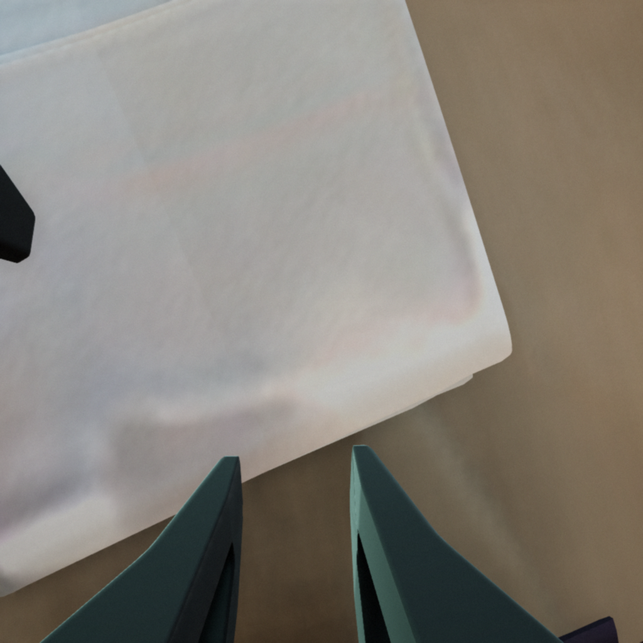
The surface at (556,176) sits ten inches from the camera.
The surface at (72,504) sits seven inches from the camera.
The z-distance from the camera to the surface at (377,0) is seven inches.
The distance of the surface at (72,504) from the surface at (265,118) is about five inches.
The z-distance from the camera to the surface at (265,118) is seven inches.
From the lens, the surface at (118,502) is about seven inches away.
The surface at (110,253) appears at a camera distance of seven inches.
